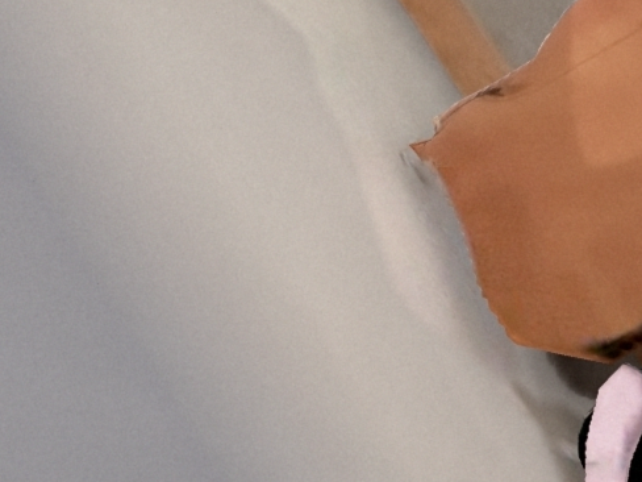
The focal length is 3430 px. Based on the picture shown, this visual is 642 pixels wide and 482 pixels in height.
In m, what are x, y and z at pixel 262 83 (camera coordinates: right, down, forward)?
(-0.032, -0.086, 1.879)

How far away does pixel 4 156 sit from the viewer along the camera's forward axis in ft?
5.487

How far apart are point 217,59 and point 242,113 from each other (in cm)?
3.6

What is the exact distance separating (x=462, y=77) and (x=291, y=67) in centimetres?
15.2

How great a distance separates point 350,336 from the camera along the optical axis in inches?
70.39

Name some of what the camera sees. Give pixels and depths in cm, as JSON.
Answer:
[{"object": "folded orange garment", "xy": [605, 223], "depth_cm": 182.6}]

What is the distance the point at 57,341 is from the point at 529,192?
34.1 centimetres

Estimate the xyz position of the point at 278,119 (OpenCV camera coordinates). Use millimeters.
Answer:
(-23, -66, 1868)

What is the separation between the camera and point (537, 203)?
1843mm

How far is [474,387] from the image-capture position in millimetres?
1841

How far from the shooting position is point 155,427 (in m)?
1.625

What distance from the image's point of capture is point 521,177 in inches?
72.96

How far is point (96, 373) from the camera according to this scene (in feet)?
5.310

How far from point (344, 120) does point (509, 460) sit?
0.734ft

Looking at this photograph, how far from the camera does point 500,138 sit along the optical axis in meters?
1.873
